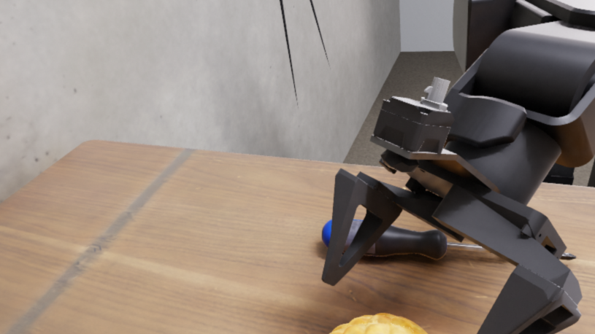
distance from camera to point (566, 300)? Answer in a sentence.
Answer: The z-distance from the camera to point (566, 300) is 8.6 in.
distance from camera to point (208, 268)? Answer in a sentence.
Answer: The z-distance from the camera to point (208, 268) is 17.7 in.
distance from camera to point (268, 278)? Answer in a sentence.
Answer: The z-distance from the camera to point (268, 278) is 16.8 in.
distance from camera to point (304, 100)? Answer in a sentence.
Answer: The z-distance from the camera to point (304, 100) is 62.9 in.
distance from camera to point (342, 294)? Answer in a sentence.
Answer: The z-distance from the camera to point (342, 294) is 15.8 in.
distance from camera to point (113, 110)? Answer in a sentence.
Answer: The z-distance from the camera to point (113, 110) is 30.8 in.
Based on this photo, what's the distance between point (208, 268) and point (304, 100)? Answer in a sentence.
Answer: Point (208, 268) and point (304, 100) sit about 47.4 in from each other.
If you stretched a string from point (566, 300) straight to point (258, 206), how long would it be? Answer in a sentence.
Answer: The distance separating point (566, 300) and point (258, 206) is roughly 13.8 in.
